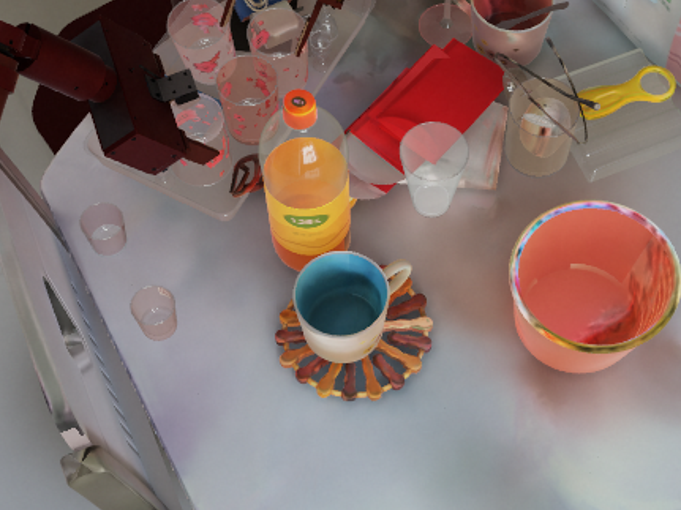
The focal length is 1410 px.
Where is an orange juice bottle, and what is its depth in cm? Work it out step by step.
Position in the image: (321, 215)
Edges: (265, 189), (349, 187)
Size in the image = sqrt((349 - 265)^2 + (189 - 187)^2) = 84 px
True size ≈ 8.3 cm
Depth = focal length * true size / size in the image = 1410 * 8.3 / 84 = 139.3 cm
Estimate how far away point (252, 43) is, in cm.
159.2
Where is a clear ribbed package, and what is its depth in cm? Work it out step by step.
Position in the image: (609, 136)
Edges: (619, 108), (640, 164)
Size in the image = sqrt((640 - 619)^2 + (164 - 108)^2) = 60 px
True size ≈ 7.1 cm
Depth = focal length * true size / size in the image = 1410 * 7.1 / 60 = 166.8 cm
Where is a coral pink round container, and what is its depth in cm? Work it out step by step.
Position in the image: (623, 269)
Edges: (516, 329), (662, 232)
Size in the image = sqrt((662 - 516)^2 + (329 - 232)^2) = 175 px
True size ≈ 18.2 cm
Depth = focal length * true size / size in the image = 1410 * 18.2 / 175 = 146.6 cm
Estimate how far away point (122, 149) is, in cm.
132.2
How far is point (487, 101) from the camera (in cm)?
161.2
